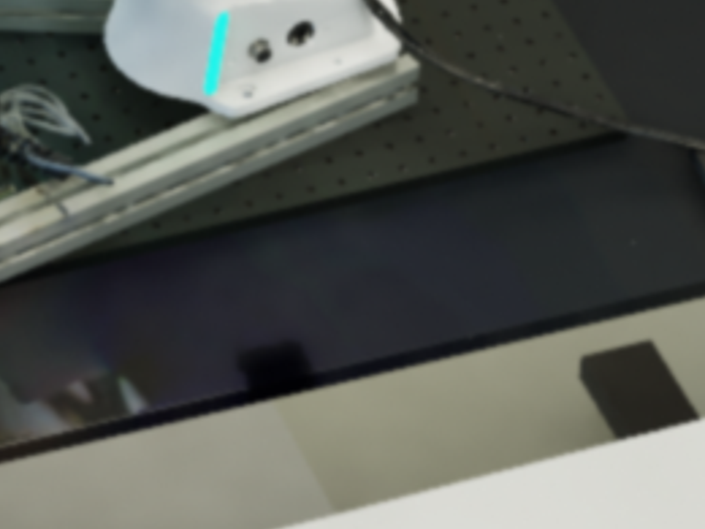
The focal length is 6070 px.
Range to the spot at pixel (484, 519)?
a. 207 cm b. 441 cm c. 940 cm d. 2005 cm
Answer: b. 441 cm
Range to the spot at pixel (58, 335)?
a. 295 cm b. 445 cm
Answer: b. 445 cm
Range to the spot at pixel (638, 402)?
a. 544 cm b. 93 cm c. 302 cm d. 168 cm
Answer: a. 544 cm
